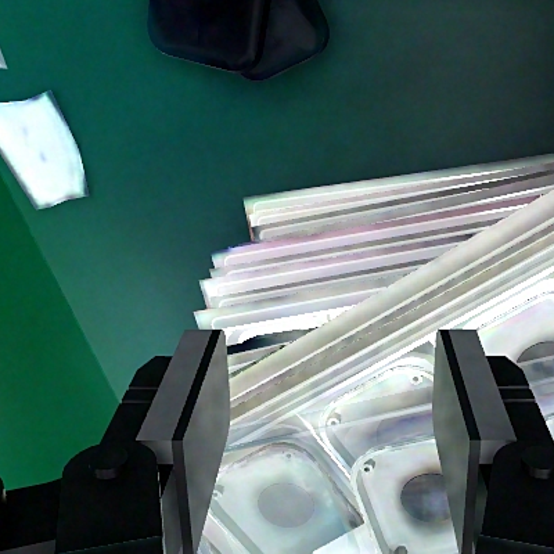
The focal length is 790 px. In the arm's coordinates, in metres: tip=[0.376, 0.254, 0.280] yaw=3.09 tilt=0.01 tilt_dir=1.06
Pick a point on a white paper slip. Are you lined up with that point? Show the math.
White paper slip: pixel (46, 180)
Going straight down, the gripper lands at: (341, 123)
Error right in the image ≈ -0.127 m
Error up in the image ≈ -0.025 m
Image right, in the arm's axes = (cos(yaw), sin(yaw)) = (cos(3.09), sin(3.09)) = (-0.999, 0.052)
Image up, in the arm's axes = (-sin(yaw), cos(yaw)) = (-0.052, -0.999)
Move = error right × image right + error up × image up = -0.127 × (-0.999, 0.052) + (-0.025) × (-0.052, -0.999) = (0.128, 0.018) m
New position = tip + move = (0.376, 0.254) + (0.128, 0.018) = (0.504, 0.272) m
Length of the move = √(0.128² + 0.018²) = 0.129 m
Lined up (within 0.02 m)? 0.129 ≥ 0.02, so no
